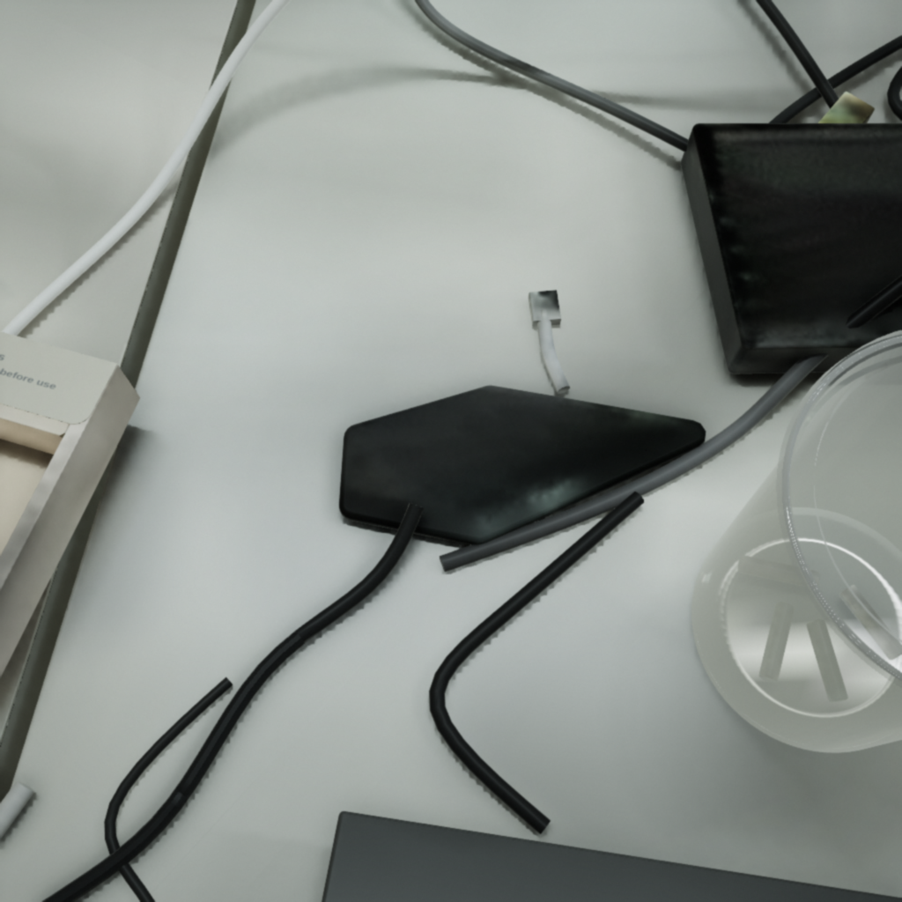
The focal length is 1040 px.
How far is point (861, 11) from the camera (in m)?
0.520
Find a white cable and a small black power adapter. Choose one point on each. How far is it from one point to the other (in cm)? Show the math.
White cable: at (21, 789), depth ≈ 36.2 cm
Small black power adapter: at (520, 469), depth ≈ 41.3 cm
Difference in the image plane ≈ 20.8 cm
Depth difference = 41.3 - 36.2 = 5.1 cm
Distance = √(difference in the image plane² + depth difference²) = √(20.8² + 5.1²) = 21.4 cm
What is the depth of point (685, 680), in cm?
38.9
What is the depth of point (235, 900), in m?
0.357
